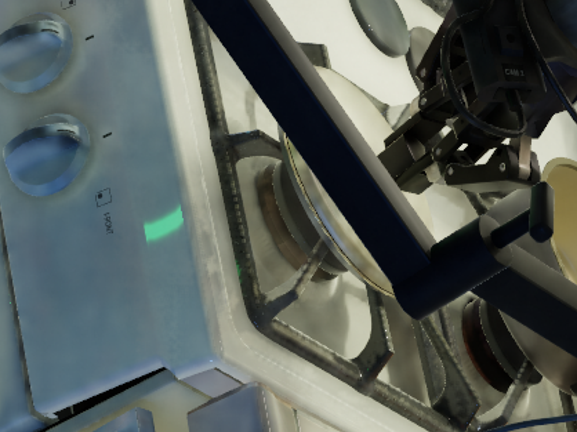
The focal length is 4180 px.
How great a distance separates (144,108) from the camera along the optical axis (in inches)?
99.57

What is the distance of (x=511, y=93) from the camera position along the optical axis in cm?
241.8

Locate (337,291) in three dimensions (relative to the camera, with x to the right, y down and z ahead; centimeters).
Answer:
(3.1, 4.9, 267.8)

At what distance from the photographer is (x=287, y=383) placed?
2.484 m

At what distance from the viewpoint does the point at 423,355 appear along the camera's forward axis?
267.8 centimetres

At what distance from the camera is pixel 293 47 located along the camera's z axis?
6.512ft

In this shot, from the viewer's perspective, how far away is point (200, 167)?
2.519 metres

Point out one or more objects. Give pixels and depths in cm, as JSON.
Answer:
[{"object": "stove knob", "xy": [64, 155], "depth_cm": 252.2}]

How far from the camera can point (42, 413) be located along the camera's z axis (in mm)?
2467

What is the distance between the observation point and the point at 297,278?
251.3 centimetres

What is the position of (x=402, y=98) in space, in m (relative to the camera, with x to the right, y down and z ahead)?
(0.077, -0.080, 2.835)

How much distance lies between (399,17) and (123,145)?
0.409 metres
